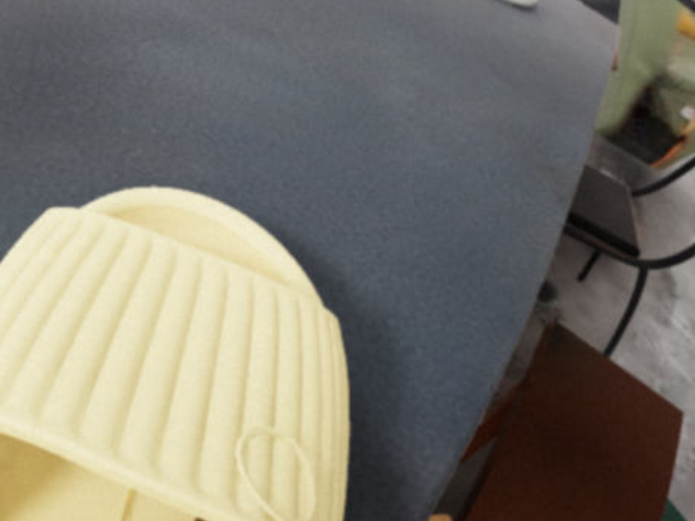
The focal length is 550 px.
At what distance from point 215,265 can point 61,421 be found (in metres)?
0.06

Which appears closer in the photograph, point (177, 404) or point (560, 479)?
point (177, 404)

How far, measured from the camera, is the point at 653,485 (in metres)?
0.64

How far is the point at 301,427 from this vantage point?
11.2 cm

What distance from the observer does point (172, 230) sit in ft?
0.59

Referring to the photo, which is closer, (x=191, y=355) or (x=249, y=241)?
(x=191, y=355)

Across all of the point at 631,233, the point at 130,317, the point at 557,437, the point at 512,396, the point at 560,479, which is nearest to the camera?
the point at 130,317

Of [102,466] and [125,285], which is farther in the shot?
[125,285]

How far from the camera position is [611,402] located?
71.6 cm

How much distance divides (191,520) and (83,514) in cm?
2.7

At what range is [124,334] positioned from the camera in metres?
0.10

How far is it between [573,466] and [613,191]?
32.39 inches

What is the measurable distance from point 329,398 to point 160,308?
0.04 m

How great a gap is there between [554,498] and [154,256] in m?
0.61

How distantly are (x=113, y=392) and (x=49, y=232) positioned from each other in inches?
2.24

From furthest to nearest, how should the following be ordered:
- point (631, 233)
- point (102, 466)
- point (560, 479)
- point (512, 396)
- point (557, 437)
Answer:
point (631, 233) → point (512, 396) → point (557, 437) → point (560, 479) → point (102, 466)

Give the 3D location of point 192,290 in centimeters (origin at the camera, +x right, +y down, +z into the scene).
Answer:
(-3.5, 0.7, 12.3)

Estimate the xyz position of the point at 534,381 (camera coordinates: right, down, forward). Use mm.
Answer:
(247, 162, 698)

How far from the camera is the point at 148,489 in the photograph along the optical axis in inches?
3.03

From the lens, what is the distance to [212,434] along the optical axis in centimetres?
9.3

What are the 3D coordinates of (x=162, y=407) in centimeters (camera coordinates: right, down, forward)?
(-3.2, 2.6, 9.2)

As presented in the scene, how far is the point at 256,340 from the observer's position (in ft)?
0.40

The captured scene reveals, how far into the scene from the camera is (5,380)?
7.9 centimetres
